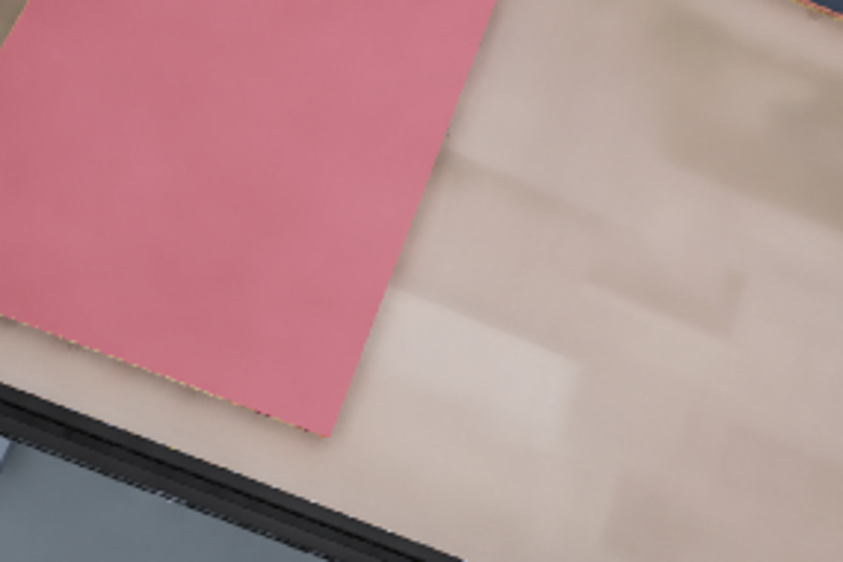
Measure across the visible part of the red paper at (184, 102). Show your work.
Physical span ≈ 22.9 cm
Opposite edges: (8, 35), (422, 193)
Apparent span = √((422 − 8)² + (193 − 35)²) = 443 px
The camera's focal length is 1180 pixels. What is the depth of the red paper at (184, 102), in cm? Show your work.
Depth = focal length × physical span / apparent span = 1180 × 22.9 / 443 = 61.0 cm
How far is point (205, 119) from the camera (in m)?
0.613
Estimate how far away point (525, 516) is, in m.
0.574
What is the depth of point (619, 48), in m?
0.688
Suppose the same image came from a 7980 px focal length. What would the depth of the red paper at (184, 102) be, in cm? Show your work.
Depth = focal length × physical span / apparent span = 7980 × 22.9 / 443 = 412.5 cm
